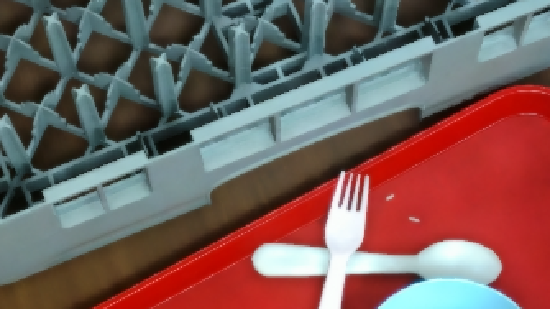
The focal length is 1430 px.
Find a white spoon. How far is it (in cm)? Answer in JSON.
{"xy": [430, 258], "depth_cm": 93.3}
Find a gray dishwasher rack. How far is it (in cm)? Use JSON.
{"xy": [25, 242], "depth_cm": 89.4}
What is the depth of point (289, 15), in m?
0.984
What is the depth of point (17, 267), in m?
0.926
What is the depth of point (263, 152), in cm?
91.3
